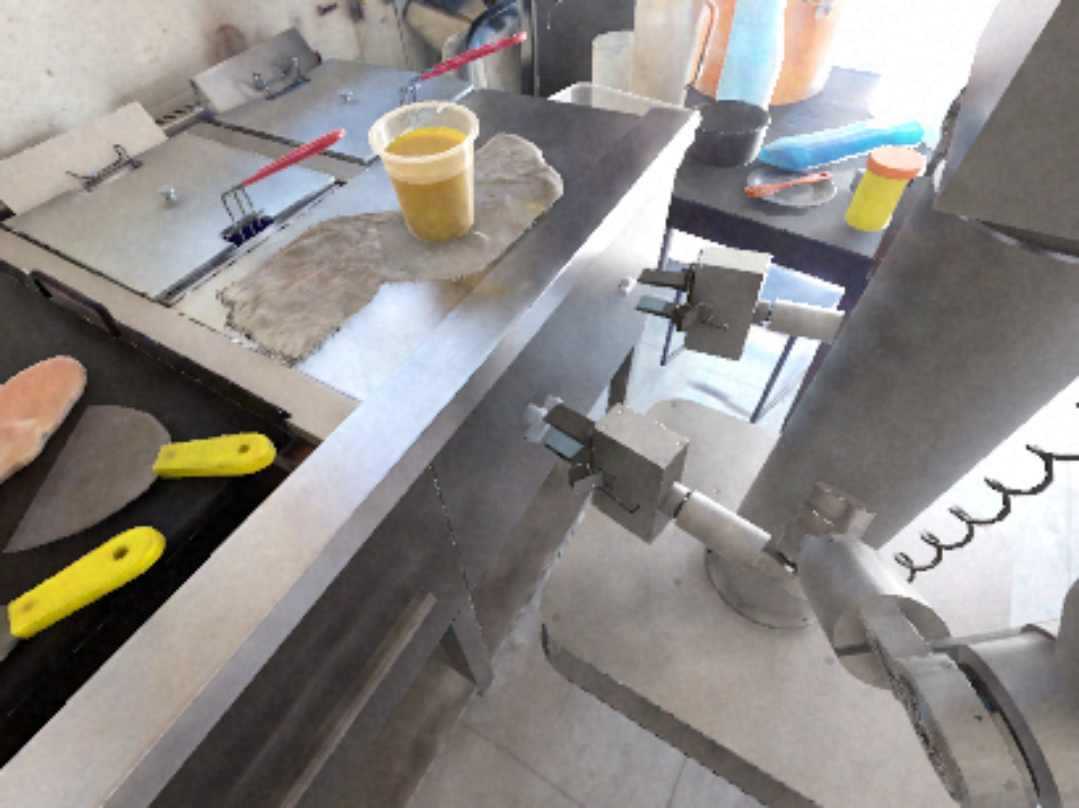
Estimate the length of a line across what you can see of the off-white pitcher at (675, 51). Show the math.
Real size ≈ 13.7 cm
Edges: (631, 48), (707, 54)
Apparent size = √((707 - 631)² + (54 - 48)²) = 76 px
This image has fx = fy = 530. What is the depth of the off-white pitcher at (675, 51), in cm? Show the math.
Distance from the camera = focal length × real size / apparent size = 530 × 13.7 / 76 = 95.5 cm
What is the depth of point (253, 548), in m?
0.373
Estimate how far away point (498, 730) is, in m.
1.072
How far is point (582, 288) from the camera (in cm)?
66.0
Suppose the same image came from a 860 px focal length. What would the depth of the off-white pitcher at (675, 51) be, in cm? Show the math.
Distance from the camera = focal length × real size / apparent size = 860 × 13.7 / 76 = 155.0 cm
